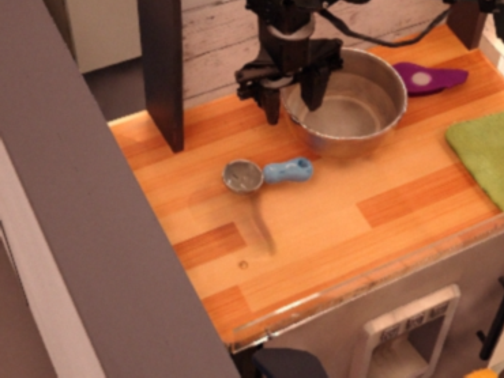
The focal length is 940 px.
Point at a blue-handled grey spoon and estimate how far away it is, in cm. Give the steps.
Position in the image: (248, 180)
Edge pixels: (222, 177), (311, 175)
Size in pixels = √((311 - 222)² + (177 - 175)²) = 89 px
Physical size ≈ 8.0 cm
Depth = focal length × physical size / size in pixels = 940 × 8.0 / 89 = 84.5 cm
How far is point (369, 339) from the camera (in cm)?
92.1
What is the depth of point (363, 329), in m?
0.916
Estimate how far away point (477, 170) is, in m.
0.885
